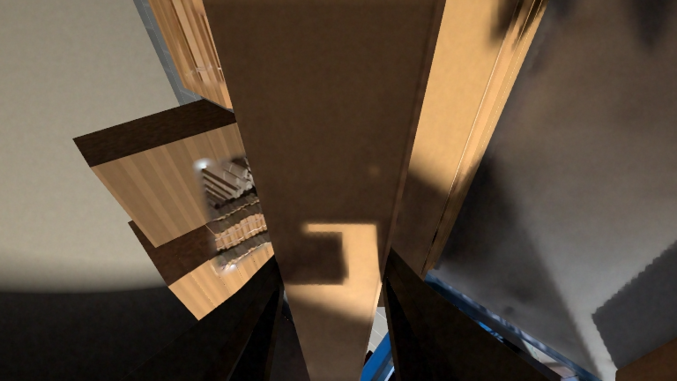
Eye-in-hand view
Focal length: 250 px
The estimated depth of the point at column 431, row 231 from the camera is 9.3 inches.
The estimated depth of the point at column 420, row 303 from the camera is 2.8 inches.
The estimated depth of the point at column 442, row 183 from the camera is 7.8 inches.
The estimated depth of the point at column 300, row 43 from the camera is 2.0 inches.
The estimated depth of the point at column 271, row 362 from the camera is 3.9 inches.
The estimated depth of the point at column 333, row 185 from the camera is 2.9 inches.
